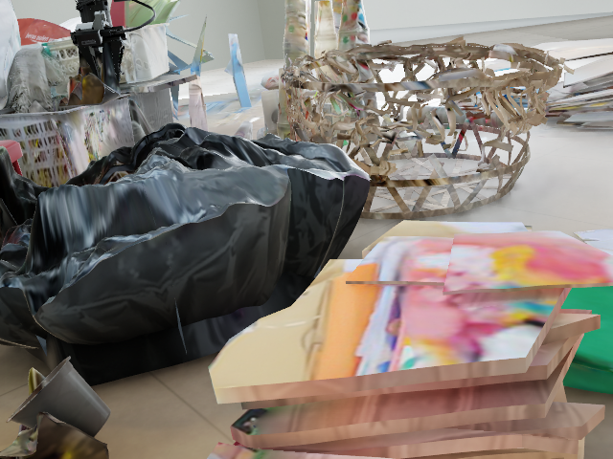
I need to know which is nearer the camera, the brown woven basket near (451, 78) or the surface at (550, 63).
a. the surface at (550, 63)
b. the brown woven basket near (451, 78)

b. the brown woven basket near (451, 78)

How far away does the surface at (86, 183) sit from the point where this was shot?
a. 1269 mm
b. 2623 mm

a. 1269 mm

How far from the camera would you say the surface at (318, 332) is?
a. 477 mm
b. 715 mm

a. 477 mm

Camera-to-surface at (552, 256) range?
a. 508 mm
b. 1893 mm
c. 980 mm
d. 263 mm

a. 508 mm

